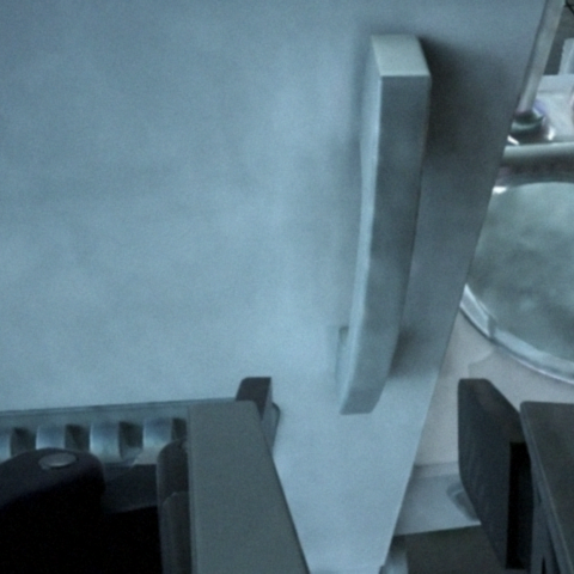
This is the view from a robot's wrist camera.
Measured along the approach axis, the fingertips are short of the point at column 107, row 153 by 2.7cm.
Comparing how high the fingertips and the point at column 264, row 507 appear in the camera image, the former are higher.
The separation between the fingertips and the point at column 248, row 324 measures 7.9cm.
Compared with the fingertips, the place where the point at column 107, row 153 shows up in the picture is higher.
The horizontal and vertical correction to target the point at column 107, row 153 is 5.8cm left and 5.6cm up.
